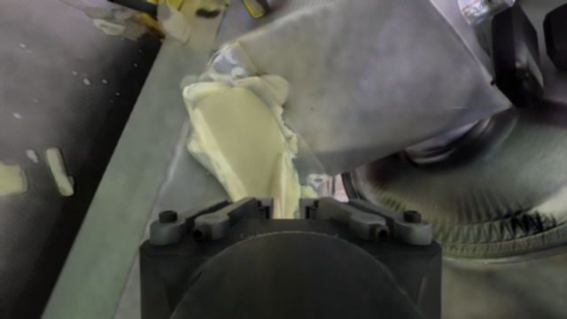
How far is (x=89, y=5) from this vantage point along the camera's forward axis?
0.693 ft

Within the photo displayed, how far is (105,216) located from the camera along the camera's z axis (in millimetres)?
150

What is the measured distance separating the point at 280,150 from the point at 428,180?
0.16m

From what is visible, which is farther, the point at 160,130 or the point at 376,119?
the point at 376,119

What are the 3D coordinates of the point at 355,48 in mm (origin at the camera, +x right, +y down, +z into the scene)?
(52, -80, 164)

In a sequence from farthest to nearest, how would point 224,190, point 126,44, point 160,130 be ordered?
point 126,44 → point 224,190 → point 160,130

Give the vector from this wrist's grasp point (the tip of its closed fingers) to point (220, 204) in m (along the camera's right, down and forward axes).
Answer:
(-0.030, -0.014, -0.089)

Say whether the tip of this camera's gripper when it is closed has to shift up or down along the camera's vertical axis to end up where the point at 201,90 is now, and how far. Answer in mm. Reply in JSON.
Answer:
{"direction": "up", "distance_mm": 81}

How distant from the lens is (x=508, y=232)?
0.583 ft

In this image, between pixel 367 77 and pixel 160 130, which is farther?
pixel 367 77

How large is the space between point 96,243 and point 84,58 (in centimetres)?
17.0

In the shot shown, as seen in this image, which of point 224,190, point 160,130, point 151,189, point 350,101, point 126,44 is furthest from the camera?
point 126,44

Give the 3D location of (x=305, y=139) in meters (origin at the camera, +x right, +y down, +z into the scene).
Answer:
(0.025, -0.023, 0.258)

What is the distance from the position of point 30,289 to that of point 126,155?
0.13 m

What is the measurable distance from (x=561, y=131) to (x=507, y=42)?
77mm

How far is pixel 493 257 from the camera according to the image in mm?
183

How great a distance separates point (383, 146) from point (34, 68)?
316mm

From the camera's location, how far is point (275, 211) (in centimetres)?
20.5

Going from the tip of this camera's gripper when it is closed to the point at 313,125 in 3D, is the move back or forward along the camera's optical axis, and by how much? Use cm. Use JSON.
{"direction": "forward", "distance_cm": 4.7}

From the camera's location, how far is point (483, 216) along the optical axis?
0.631 feet

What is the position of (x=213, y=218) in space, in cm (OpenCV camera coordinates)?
(-2.3, 1.9, 7.5)

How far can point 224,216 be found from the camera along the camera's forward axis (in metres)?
0.08

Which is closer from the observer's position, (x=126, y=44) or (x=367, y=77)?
(x=367, y=77)

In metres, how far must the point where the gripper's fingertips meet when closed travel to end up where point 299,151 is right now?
0.10

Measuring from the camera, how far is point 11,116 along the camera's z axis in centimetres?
16.9

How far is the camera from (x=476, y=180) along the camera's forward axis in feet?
0.67

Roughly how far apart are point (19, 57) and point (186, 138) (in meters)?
0.15
